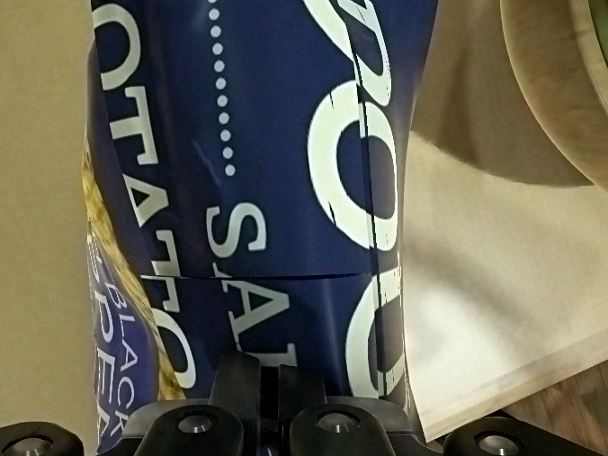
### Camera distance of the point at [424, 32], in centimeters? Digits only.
20.2

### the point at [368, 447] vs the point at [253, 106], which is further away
point at [253, 106]

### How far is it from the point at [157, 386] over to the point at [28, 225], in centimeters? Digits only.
15.6

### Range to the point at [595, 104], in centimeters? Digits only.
26.2

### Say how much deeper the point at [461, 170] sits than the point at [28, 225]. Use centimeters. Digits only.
6.5

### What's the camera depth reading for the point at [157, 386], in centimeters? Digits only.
21.2

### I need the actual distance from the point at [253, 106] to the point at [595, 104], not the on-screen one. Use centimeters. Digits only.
21.0

